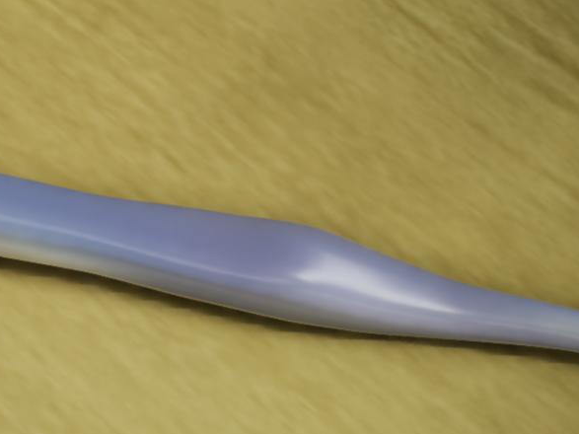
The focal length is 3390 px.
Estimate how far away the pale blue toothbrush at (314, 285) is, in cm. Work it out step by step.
True span: about 1.5 cm
Opposite edges: (307, 324), (325, 229)
Span in the image = sqrt((325 - 307)^2 + (324 - 229)^2) = 97 px
Depth = focal length * true span / span in the image = 3390 * 1.5 / 97 = 52.4 cm
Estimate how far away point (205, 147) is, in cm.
54.3
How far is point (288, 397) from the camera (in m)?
0.510
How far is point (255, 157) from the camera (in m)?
0.542
